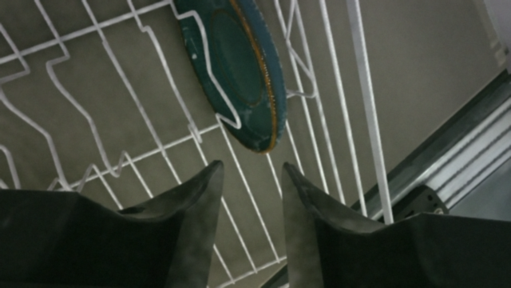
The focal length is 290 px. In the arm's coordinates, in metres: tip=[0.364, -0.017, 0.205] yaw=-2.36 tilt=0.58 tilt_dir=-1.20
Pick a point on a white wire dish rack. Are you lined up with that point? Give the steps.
White wire dish rack: pixel (130, 161)
Spot straight below the gripper: (220, 99)
Offset right in the image ~ -0.083 m
Offset up in the image ~ -0.051 m
Image right, in the arm's axes = (cos(yaw), sin(yaw)) = (cos(-2.36), sin(-2.36)) = (-0.710, -0.704)
Image up, in the arm's axes = (-sin(yaw), cos(yaw)) = (0.704, -0.710)
Move = offset right * image right + offset up * image up = -0.083 * (-0.710, -0.704) + (-0.051) * (0.704, -0.710) = (0.023, 0.095) m
Goal = tip + move = (0.364, -0.017) + (0.023, 0.095) = (0.387, 0.078) m
Distance to move = sqrt(0.023**2 + 0.095**2) = 0.098 m
Lined up (within 0.02 m)? 0.098 >= 0.02, so no
